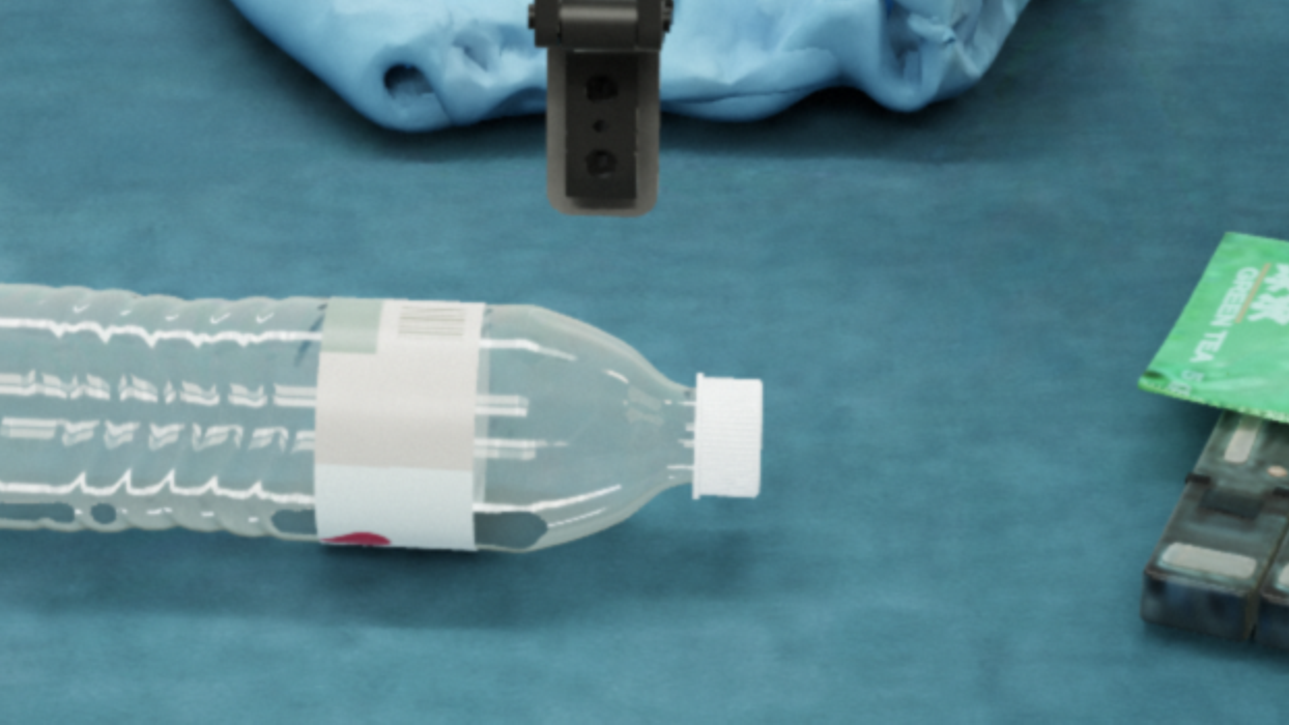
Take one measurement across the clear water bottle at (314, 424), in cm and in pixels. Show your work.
Real size ≈ 6.3 cm
Edges: (309, 540), (320, 298)
Apparent size = √((320 − 309)² + (540 − 298)²) = 242 px
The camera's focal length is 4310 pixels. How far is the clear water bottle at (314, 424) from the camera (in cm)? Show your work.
Depth = focal length × real size ÷ apparent size = 4310 × 6.3 ÷ 242 = 112.2 cm
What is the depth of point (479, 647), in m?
1.093
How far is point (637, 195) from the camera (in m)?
0.855
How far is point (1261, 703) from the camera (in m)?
1.062
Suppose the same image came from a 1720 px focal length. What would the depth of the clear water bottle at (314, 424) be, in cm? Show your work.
Depth = focal length × real size ÷ apparent size = 1720 × 6.3 ÷ 242 = 44.8 cm
